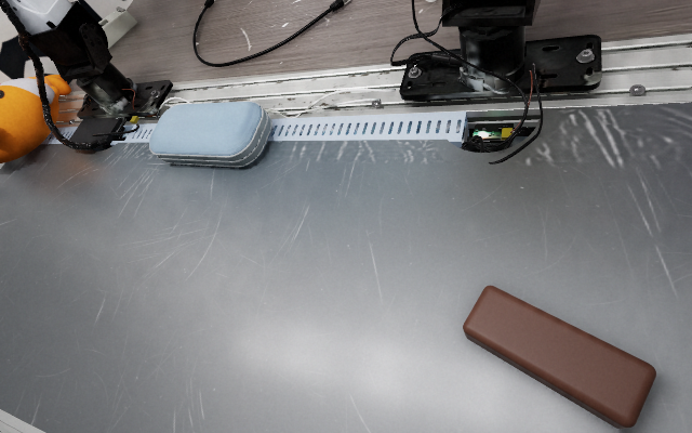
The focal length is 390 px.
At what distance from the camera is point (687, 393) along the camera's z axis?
0.839 feet

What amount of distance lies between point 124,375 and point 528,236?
0.428 m

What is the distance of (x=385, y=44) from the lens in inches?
21.17

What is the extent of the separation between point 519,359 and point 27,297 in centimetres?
61.2

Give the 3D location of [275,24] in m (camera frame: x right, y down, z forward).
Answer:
(-0.121, -0.328, 0.665)

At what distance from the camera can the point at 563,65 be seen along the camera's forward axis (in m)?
0.395

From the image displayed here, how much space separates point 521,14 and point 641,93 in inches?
5.52

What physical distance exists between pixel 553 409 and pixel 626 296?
0.102 metres

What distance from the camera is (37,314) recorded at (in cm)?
50.7

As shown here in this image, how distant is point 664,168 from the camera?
0.330 metres

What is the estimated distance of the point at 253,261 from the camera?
0.429 meters

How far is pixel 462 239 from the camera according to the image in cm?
36.0

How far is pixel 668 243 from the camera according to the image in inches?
11.87

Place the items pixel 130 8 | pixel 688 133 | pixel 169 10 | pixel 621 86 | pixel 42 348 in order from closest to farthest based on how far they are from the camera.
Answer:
pixel 688 133
pixel 621 86
pixel 42 348
pixel 169 10
pixel 130 8

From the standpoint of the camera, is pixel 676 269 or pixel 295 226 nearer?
pixel 676 269

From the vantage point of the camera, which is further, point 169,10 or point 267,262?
point 169,10

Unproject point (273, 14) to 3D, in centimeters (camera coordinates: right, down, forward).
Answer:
(-12.8, -35.4, 68.4)
